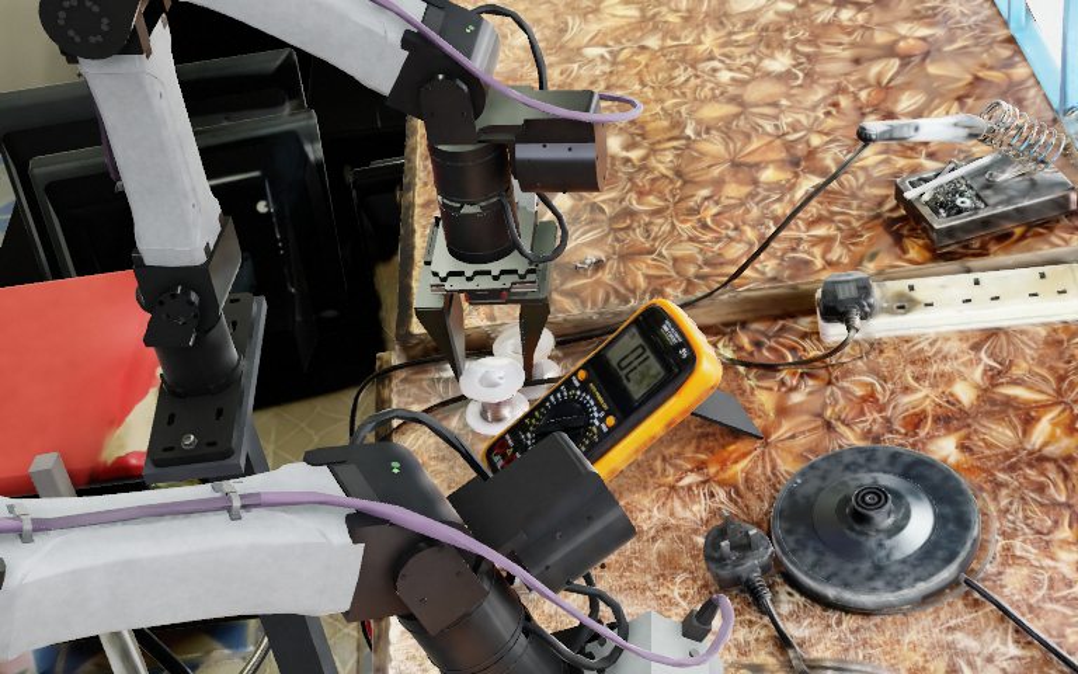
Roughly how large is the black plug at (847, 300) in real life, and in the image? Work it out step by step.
Physical size ≈ 4.4 cm
Edge pixels: (821, 295), (877, 306)
Size in the image = √((877 - 821)² + (306 - 295)²) = 57 px
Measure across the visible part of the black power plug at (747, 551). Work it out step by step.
Physical size ≈ 4.8 cm
Edge pixels: (726, 589), (760, 530)
Size in the image = √((760 - 726)² + (589 - 530)²) = 68 px
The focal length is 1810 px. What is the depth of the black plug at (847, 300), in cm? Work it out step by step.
Distance from the camera = focal length · physical size / size in the image = 1810 · 4.4 / 57 = 139.7 cm
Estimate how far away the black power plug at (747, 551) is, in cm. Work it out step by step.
Distance from the camera = focal length · physical size / size in the image = 1810 · 4.8 / 68 = 127.8 cm
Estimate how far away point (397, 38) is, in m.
1.229
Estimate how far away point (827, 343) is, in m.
1.438
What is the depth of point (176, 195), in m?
1.361
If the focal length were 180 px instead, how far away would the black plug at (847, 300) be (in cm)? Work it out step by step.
Distance from the camera = focal length · physical size / size in the image = 180 · 4.4 / 57 = 13.9 cm
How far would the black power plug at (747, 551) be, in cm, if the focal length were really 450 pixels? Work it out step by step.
Distance from the camera = focal length · physical size / size in the image = 450 · 4.8 / 68 = 31.8 cm
